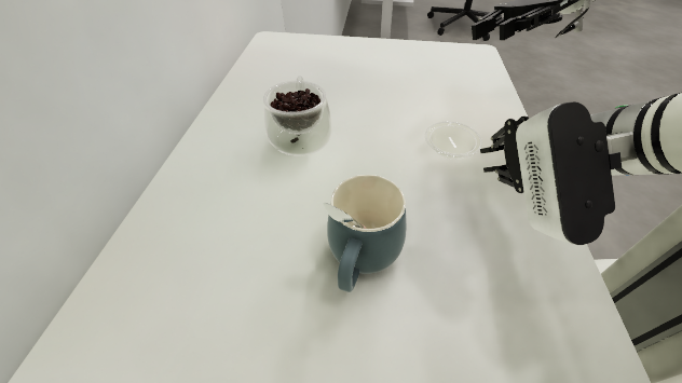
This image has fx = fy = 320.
Q1. From where the camera is, is the dark blue cup at [381, 244] the more distant one compared to the clear glass saucer at [453, 140]? (Y/N)
A1. N.

Q2. Checking: how far is point [69, 235] from my camera right now?
A2. 393 mm from the camera.

Q3. Say the depth of point [558, 234].
A3. 218 mm or so.

Q4. Give the depth of point [59, 351] relative to the camera.
A4. The camera is 335 mm from point [59, 351].

Q5. Work out how much farther point [505, 113] lies from the camera than point [489, 331] does.
A5. It's 264 mm farther away.

Q6. How much distance separates the camera from point [48, 35]?
A6. I'd estimate 359 mm.

